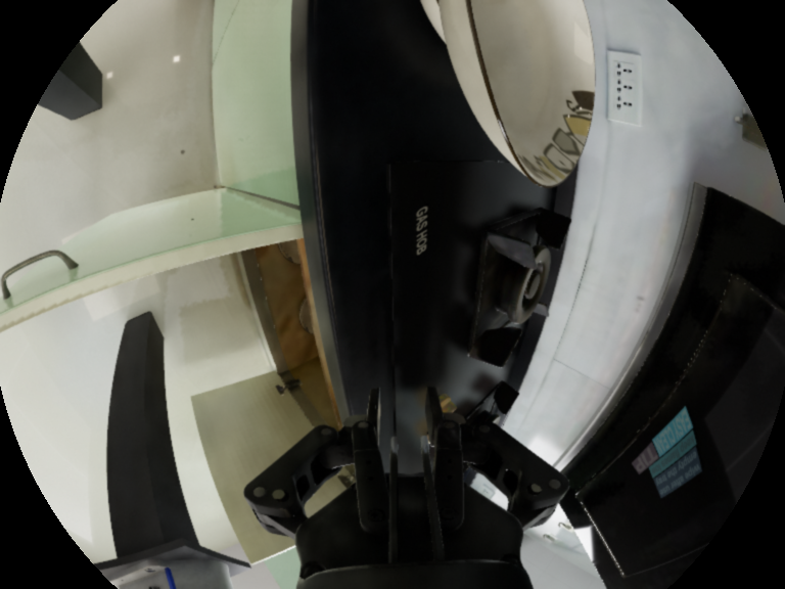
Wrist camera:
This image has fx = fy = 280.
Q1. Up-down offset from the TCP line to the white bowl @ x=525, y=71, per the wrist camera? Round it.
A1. Up 9 inches

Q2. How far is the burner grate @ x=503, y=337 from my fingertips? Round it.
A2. 11 inches

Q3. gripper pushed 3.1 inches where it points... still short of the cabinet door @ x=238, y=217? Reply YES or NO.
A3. YES

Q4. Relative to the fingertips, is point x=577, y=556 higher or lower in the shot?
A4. Lower

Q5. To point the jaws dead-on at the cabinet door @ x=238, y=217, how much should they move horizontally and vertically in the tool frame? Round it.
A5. Left 7 inches, then up 5 inches

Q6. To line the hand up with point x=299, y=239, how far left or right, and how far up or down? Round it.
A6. Left 7 inches, then up 4 inches

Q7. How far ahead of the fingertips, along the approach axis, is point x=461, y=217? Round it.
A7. 6 inches

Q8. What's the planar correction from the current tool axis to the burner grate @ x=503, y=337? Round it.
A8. Right 6 inches, then down 2 inches

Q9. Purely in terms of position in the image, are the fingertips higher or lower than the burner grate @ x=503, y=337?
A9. Lower

